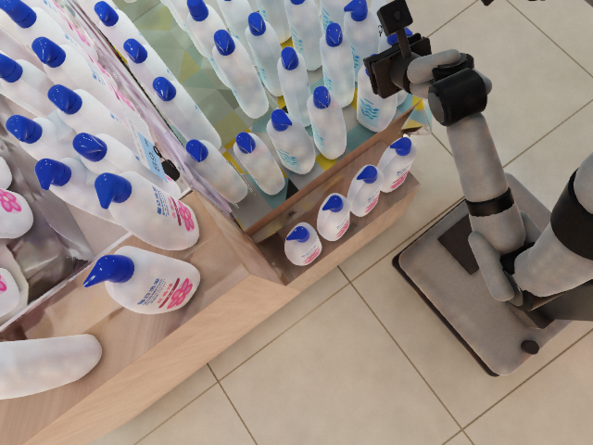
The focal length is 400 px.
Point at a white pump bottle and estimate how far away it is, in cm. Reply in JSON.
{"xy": [204, 152], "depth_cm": 76.0}
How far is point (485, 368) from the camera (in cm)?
125.2
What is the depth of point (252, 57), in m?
1.040
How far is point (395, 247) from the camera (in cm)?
146.8
